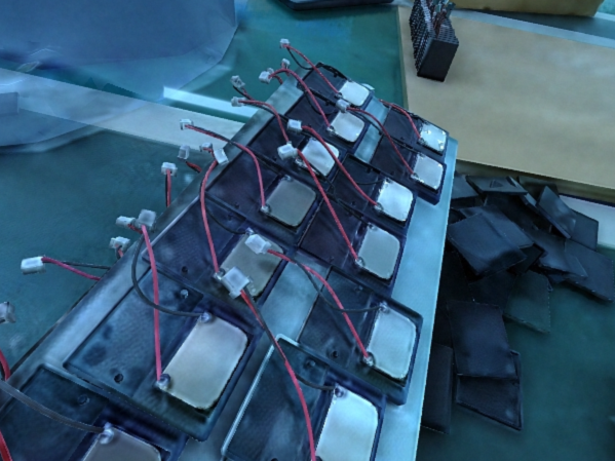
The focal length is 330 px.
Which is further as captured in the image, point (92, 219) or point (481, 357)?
point (92, 219)

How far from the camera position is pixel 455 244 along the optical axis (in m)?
0.158

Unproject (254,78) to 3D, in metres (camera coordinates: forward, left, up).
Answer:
(0.273, 0.044, 0.127)

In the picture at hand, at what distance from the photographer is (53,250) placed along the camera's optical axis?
0.153m

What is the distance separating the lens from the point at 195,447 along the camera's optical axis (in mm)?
65

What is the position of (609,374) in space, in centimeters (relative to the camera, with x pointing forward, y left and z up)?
(14.1, -13.3, -6.3)

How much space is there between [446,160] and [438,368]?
0.087 m

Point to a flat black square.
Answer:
(495, 251)

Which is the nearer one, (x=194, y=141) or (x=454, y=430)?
(x=454, y=430)

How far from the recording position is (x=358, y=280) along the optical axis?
3.65 inches

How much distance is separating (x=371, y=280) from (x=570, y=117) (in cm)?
28.5

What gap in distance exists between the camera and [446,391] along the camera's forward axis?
126mm

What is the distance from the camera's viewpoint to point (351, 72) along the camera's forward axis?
300 mm

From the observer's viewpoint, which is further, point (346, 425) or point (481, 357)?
point (481, 357)

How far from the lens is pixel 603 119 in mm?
270

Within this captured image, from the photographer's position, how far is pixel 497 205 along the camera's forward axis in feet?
0.616

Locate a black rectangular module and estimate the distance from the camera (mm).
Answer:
(400, 202), 114 mm

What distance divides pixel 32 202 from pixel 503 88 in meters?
0.354

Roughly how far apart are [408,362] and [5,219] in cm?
19.2
